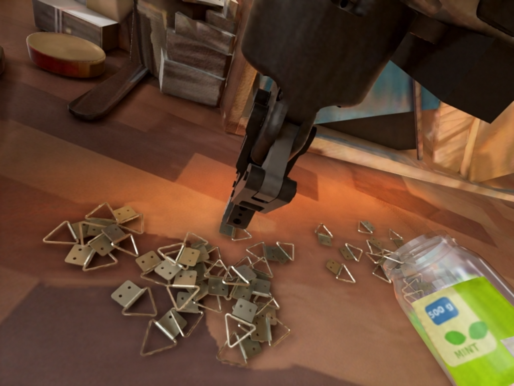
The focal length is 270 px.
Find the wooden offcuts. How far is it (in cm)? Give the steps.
Location: (206, 52)
Edge pixels: (166, 38), (232, 55)
Apparent span = sqrt((232 - 166)^2 + (55 - 38)^2) = 68 px
Physical span: about 8.7 cm
Depth = focal length * physical span / apparent span = 270 * 8.7 / 68 = 34.5 cm
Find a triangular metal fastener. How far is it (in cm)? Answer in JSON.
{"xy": [228, 231], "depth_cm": 24.2}
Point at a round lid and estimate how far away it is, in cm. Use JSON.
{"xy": [69, 53], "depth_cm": 32.8}
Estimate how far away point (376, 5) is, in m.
0.102
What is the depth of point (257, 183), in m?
0.128
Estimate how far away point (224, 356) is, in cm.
17.0
